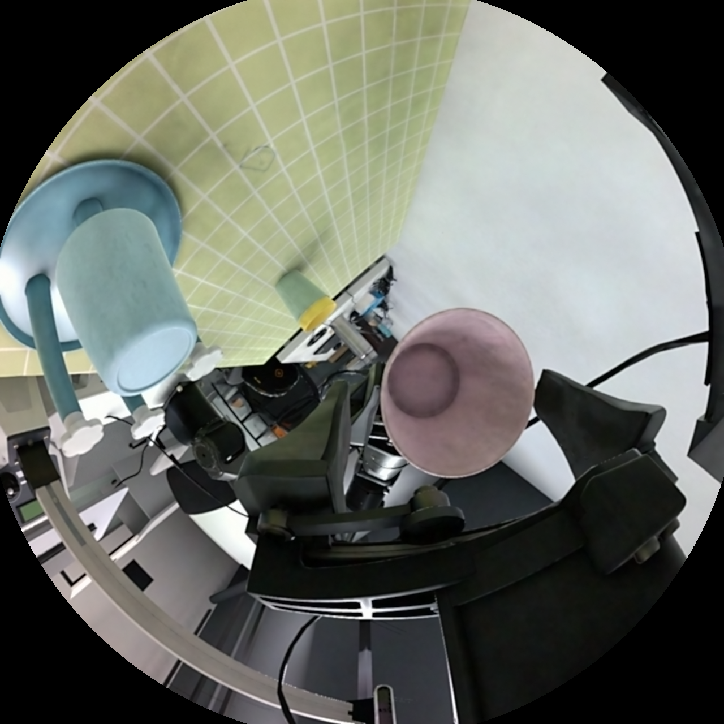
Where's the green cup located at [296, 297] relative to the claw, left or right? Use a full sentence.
The lateral correction needed for the green cup located at [296, 297] is to the left.
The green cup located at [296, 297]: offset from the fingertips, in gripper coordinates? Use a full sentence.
In the end effector's own frame, reaching the green cup located at [296, 297] takes a move of 15.7 cm left, 2.7 cm down and 33.4 cm forward.
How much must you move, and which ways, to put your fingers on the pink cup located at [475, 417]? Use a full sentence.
In the tool frame, the pink cup located at [475, 417] is offset from the fingertips by 2.3 cm right, 3.0 cm down and 1.5 cm forward.
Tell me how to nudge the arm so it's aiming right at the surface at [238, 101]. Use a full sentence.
Before approaching the surface at [238, 101], the arm must first move 13.8 cm left and 19.2 cm up.
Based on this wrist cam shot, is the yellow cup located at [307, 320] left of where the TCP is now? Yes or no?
Yes.
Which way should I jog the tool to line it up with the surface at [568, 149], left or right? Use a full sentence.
The surface at [568, 149] lies to the gripper's right.
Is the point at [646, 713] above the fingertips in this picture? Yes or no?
No.
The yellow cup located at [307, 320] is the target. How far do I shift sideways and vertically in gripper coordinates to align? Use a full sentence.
The sideways and vertical offset from the gripper's axis to the yellow cup located at [307, 320] is 13.5 cm left and 6.4 cm down.
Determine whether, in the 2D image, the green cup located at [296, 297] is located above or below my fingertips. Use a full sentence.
The green cup located at [296, 297] appears above the fingertips in the 2D image.
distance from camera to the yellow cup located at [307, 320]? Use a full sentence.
The yellow cup located at [307, 320] is at a depth of 43.2 cm.
